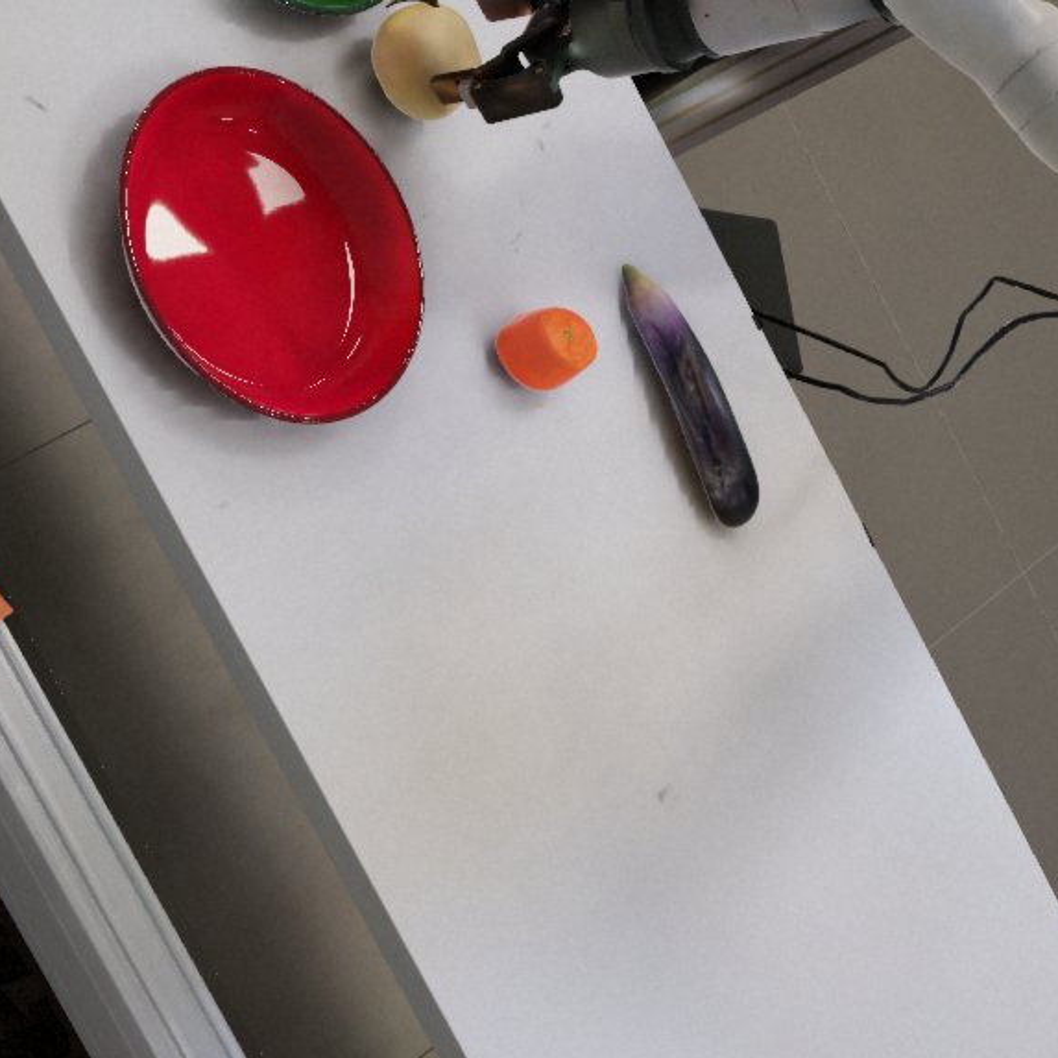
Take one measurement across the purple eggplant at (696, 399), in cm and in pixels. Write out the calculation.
Real size: about 19.3 cm
Opposite edges: (646, 277), (747, 521)
Apparent size = sqrt((747 - 646)^2 + (521 - 277)^2) = 264 px
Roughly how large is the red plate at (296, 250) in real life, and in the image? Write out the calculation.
Real size: about 24.6 cm
Opposite edges: (184, 76), (354, 415)
Apparent size = sqrt((354 - 184)^2 + (415 - 76)^2) = 379 px
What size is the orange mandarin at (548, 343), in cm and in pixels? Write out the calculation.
Real size: about 6.5 cm
Opposite edges: (511, 375), (581, 317)
Apparent size = sqrt((581 - 511)^2 + (375 - 317)^2) = 91 px
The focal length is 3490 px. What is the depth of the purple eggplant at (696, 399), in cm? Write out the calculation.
Depth = focal length * real size / apparent size = 3490 * 19.3 / 264 = 255.1 cm
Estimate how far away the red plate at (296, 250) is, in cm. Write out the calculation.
Depth = focal length * real size / apparent size = 3490 * 24.6 / 379 = 226.5 cm
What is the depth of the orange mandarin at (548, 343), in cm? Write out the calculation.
Depth = focal length * real size / apparent size = 3490 * 6.5 / 91 = 249.3 cm
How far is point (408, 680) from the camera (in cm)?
230.5
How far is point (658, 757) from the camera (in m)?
2.448
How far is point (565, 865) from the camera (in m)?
2.357
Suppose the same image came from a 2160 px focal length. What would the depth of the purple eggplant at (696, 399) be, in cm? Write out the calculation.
Depth = focal length * real size / apparent size = 2160 * 19.3 / 264 = 157.9 cm
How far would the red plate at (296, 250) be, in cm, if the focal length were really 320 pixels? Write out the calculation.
Depth = focal length * real size / apparent size = 320 * 24.6 / 379 = 20.8 cm
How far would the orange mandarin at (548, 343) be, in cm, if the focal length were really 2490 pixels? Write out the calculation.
Depth = focal length * real size / apparent size = 2490 * 6.5 / 91 = 177.9 cm
